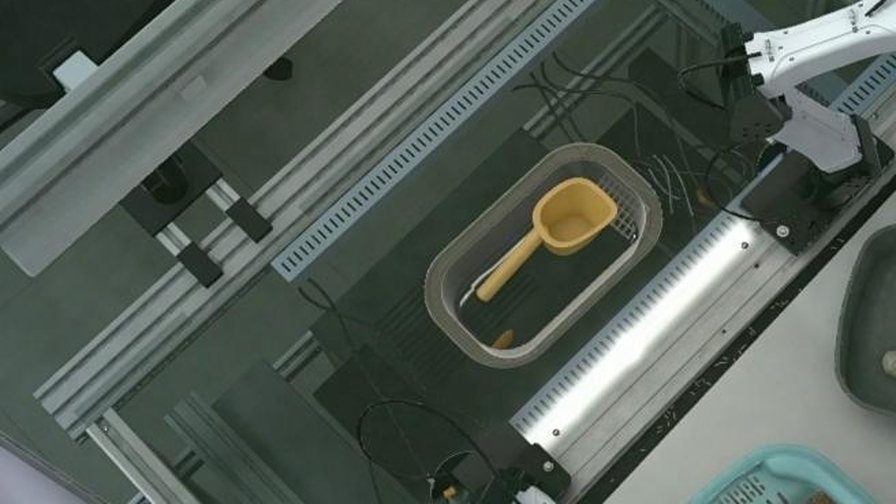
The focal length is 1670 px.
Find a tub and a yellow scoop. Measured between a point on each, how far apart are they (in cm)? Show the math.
Tub: at (456, 283), depth ≈ 221.1 cm
Yellow scoop: at (567, 221), depth ≈ 224.4 cm
Offset across the image ≈ 16.8 cm
Depth offset = 224.4 − 221.1 = 3.3 cm
Straight-line distance = √(offset across the image² + depth offset²) = √(16.8² + 3.3²) = 17.1 cm
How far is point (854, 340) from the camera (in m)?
2.163
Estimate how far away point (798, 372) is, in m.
2.157
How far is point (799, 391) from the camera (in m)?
2.148
